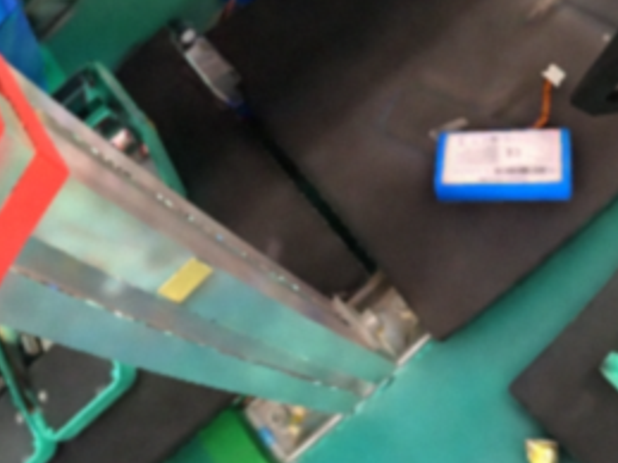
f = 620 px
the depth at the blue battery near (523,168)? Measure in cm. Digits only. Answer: 28.3
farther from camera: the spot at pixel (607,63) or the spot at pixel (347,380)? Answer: spot at pixel (347,380)
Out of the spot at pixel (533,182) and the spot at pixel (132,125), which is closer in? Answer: spot at pixel (533,182)
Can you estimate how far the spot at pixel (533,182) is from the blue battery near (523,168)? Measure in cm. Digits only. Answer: 0.9
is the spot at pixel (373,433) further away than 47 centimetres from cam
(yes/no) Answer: No.
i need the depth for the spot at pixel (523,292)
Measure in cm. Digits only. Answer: 30.0
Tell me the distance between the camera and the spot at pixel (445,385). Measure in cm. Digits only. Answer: 30.1
